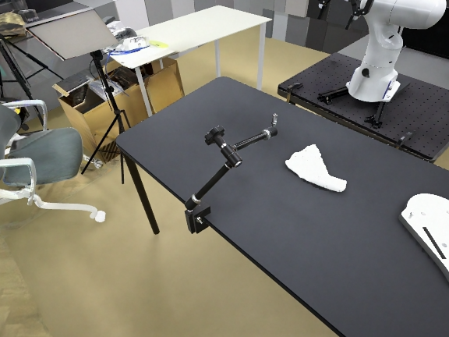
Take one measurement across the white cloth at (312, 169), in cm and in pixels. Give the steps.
Physical size: about 17.0 cm
Edges: (298, 152), (329, 189)
Apparent size = sqrt((329 - 298)^2 + (189 - 152)^2) = 48 px
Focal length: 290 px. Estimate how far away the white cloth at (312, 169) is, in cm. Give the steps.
Depth = focal length * physical size / apparent size = 290 * 17.0 / 48 = 102.7 cm
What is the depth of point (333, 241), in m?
0.821
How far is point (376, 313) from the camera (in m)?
0.685
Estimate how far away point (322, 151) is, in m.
1.068
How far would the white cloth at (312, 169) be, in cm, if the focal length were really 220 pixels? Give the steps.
Depth = focal length * physical size / apparent size = 220 * 17.0 / 48 = 77.9 cm
